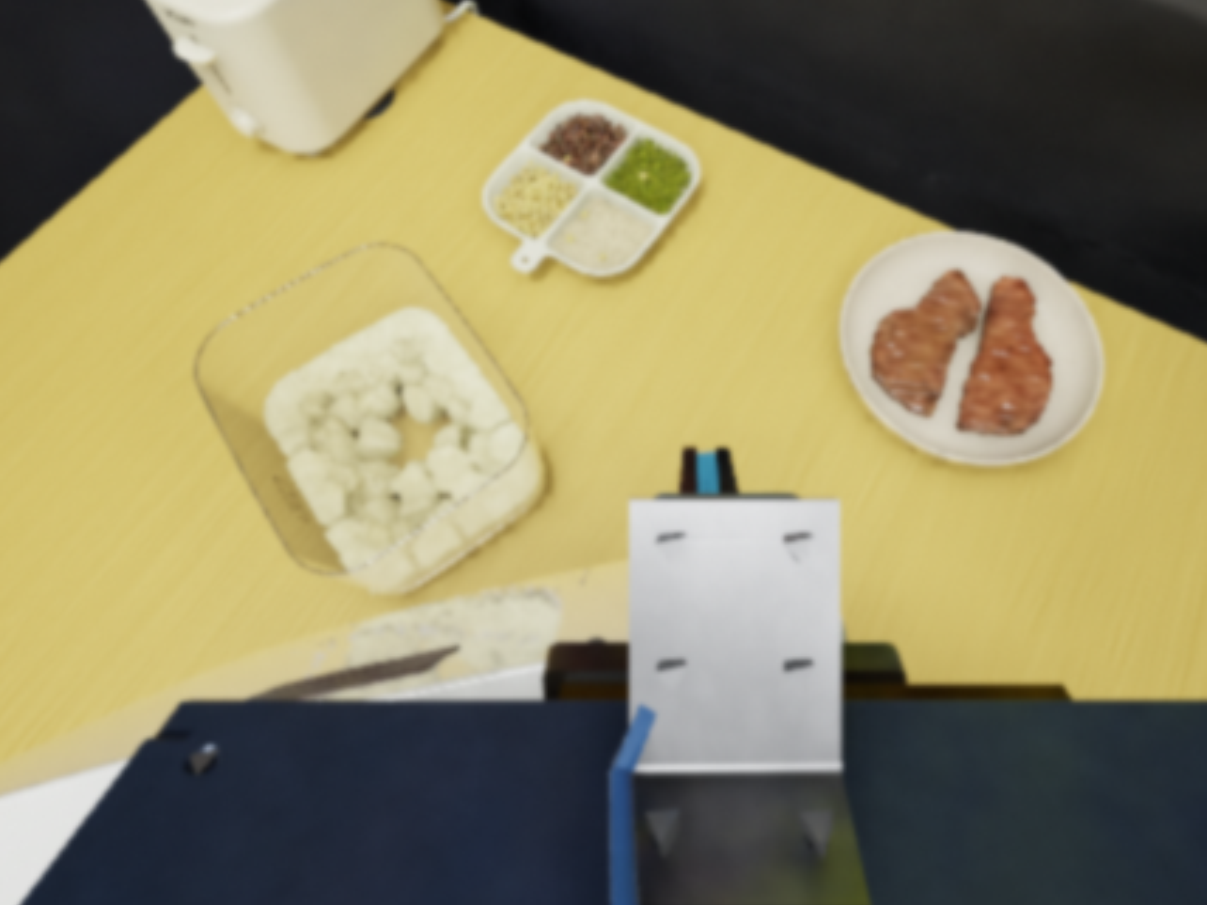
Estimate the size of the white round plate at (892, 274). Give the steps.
Actual size ≈ 20.7 cm
Edges: (841, 348), (1101, 348)
Size in pixels = 1101 - 841 = 260 px
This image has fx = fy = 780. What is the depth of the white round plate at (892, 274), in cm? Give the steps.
Distance = focal length * actual size / size in pixels = 780 * 20.7 / 260 = 62.1 cm
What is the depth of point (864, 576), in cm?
57.8
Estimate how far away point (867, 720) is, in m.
0.109
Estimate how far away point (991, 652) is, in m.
0.556
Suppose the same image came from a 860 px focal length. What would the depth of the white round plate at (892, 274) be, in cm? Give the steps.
Distance = focal length * actual size / size in pixels = 860 * 20.7 / 260 = 68.5 cm
